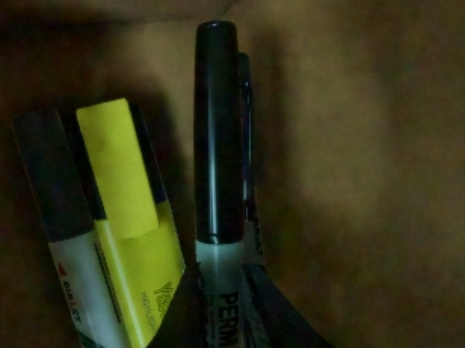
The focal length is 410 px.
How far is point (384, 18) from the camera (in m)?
0.08
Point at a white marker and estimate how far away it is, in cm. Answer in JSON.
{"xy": [76, 268], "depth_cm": 12.6}
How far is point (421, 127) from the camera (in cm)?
7.6
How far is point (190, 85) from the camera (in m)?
0.14
